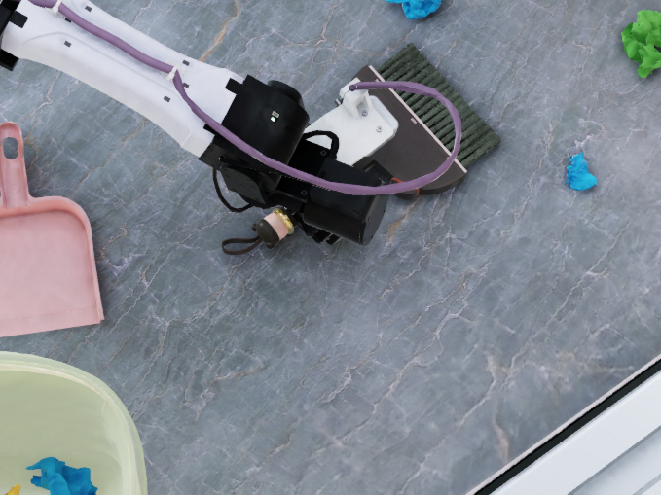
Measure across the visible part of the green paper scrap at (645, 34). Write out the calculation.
Real span ≈ 6.9 cm
Opposite edges: (645, 9), (645, 77)
Apparent span = 77 − 9 = 68 px
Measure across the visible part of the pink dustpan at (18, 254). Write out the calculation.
Real span ≈ 20.7 cm
Opposite edges: (1, 123), (29, 333)
Apparent span = √((29 − 1)² + (333 − 123)²) = 212 px
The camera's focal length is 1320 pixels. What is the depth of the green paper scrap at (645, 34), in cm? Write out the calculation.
Distance from the camera = focal length × real span / apparent span = 1320 × 6.9 / 68 = 133.9 cm
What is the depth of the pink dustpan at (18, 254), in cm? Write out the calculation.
Distance from the camera = focal length × real span / apparent span = 1320 × 20.7 / 212 = 128.9 cm
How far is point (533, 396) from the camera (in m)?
1.25
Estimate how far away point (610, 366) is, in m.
1.26
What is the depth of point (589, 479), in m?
0.30
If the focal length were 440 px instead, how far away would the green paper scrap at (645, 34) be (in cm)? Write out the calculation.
Distance from the camera = focal length × real span / apparent span = 440 × 6.9 / 68 = 44.6 cm
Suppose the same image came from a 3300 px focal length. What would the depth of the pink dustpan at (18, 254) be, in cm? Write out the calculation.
Distance from the camera = focal length × real span / apparent span = 3300 × 20.7 / 212 = 322.2 cm
